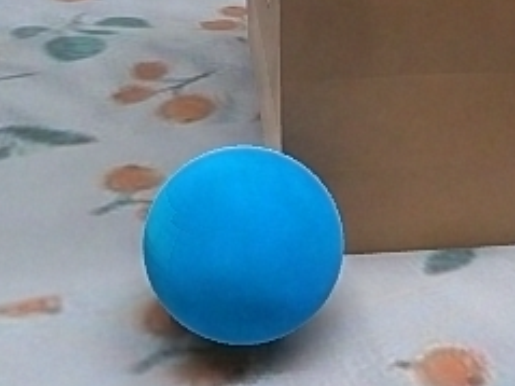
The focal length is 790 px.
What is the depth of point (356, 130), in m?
0.276
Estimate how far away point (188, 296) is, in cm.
22.8
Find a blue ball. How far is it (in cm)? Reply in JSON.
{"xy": [255, 272], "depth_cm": 22.4}
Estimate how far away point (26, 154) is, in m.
0.346
